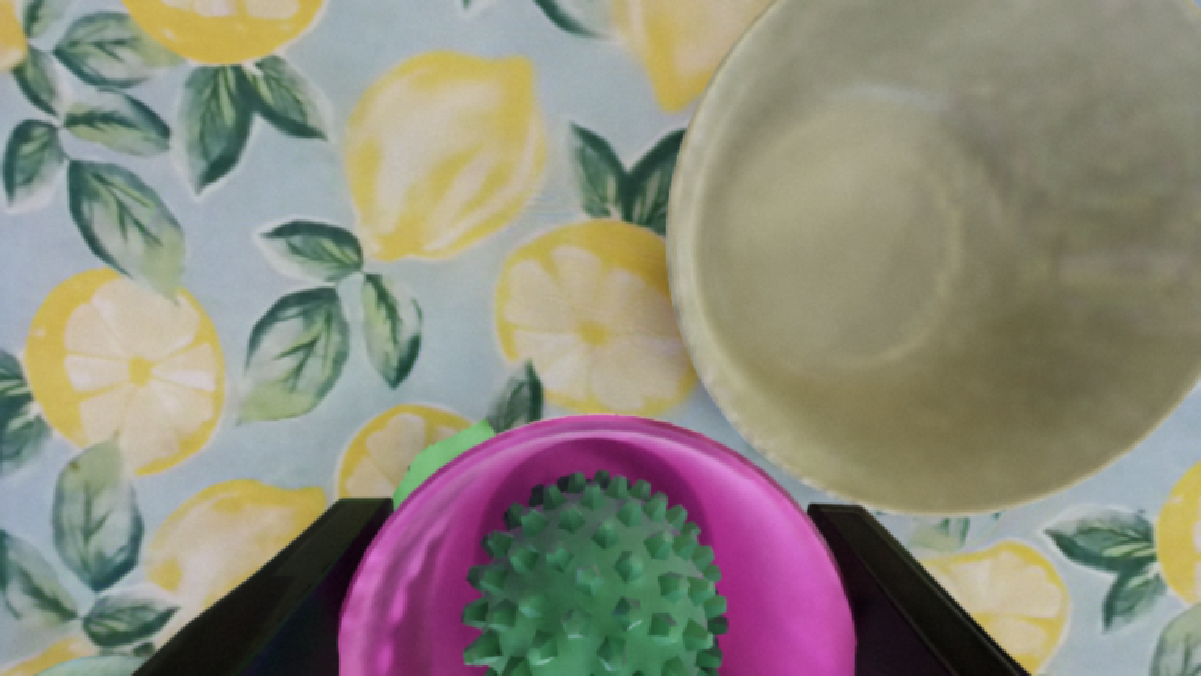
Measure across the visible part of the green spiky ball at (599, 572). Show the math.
True span ≈ 3.5 cm
Edges: (467, 572), (720, 572)
Span in the image = 720 - 467 = 253 px
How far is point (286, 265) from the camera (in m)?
0.189
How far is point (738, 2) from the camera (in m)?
0.180
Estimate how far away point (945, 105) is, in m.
0.167
